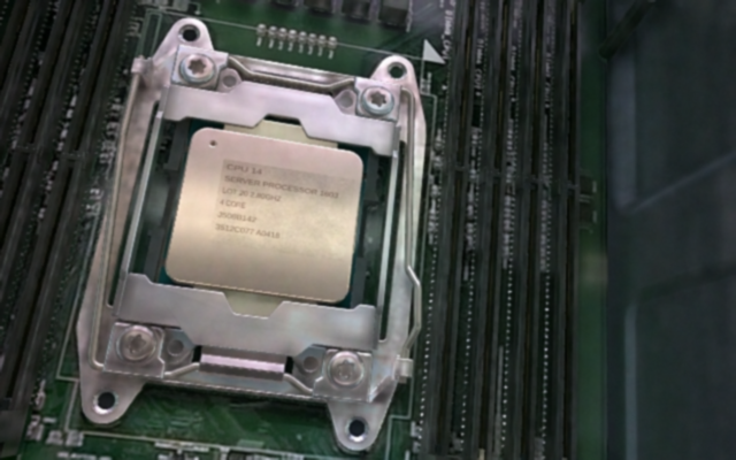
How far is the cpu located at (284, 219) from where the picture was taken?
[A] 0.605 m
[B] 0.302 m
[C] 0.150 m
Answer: [C] 0.150 m
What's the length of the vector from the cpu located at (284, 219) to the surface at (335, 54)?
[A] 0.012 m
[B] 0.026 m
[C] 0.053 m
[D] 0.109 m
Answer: [C] 0.053 m
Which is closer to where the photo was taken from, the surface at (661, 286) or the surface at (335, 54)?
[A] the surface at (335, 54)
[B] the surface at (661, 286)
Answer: [B] the surface at (661, 286)
